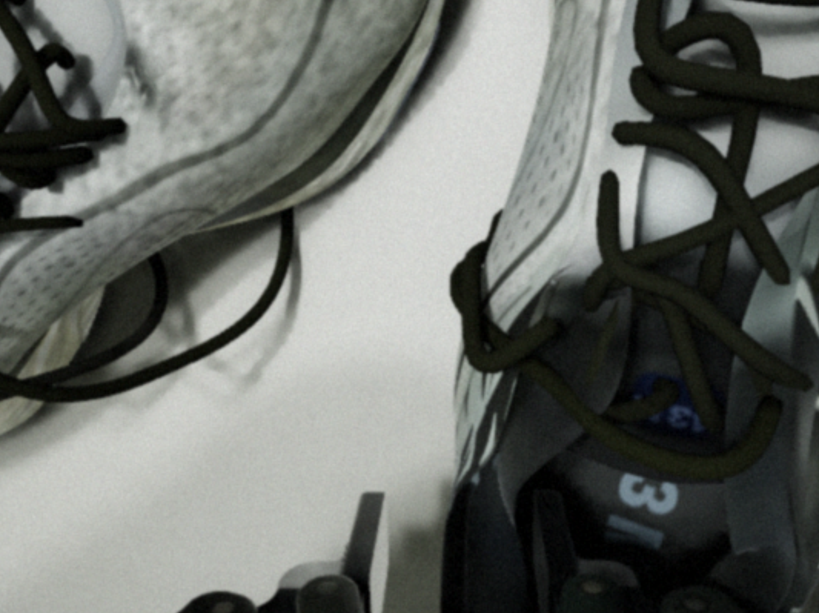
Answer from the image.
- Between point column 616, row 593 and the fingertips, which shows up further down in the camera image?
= Point column 616, row 593.
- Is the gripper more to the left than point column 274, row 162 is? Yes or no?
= No.
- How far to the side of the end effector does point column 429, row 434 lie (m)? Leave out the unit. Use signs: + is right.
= -0.010
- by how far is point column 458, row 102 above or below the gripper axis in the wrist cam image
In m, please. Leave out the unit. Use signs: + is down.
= -0.101
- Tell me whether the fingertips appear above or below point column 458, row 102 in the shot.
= Below.
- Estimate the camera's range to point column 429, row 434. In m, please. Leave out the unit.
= 0.261
